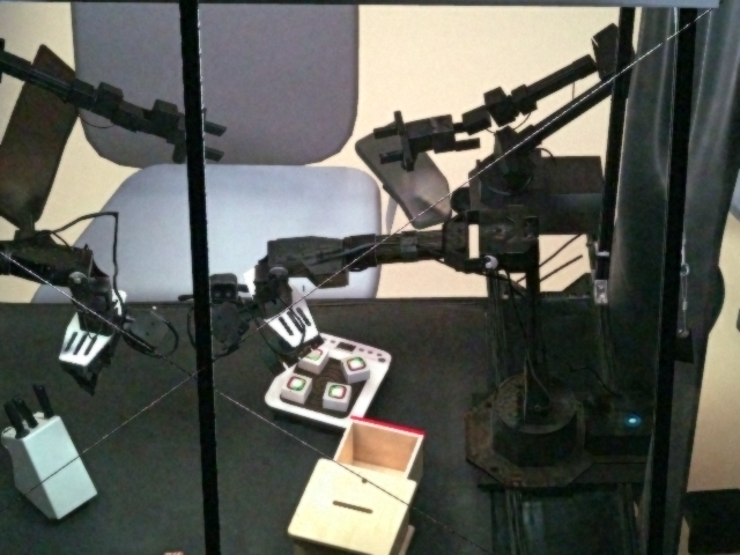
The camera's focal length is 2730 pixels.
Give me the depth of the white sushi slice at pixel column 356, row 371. Seen from the camera, the white sushi slice at pixel column 356, row 371 lies at a depth of 417 centimeters.
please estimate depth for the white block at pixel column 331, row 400 From the lens, the white block at pixel column 331, row 400 is about 413 centimeters away.
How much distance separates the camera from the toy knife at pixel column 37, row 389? The toy knife at pixel column 37, row 389 sits 398 centimeters from the camera.
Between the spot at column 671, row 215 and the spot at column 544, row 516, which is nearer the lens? The nearer to the camera, of the spot at column 544, row 516 and the spot at column 671, row 215, is the spot at column 671, row 215.
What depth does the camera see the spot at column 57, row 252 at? The z-distance from the camera to the spot at column 57, row 252 is 379 centimeters.
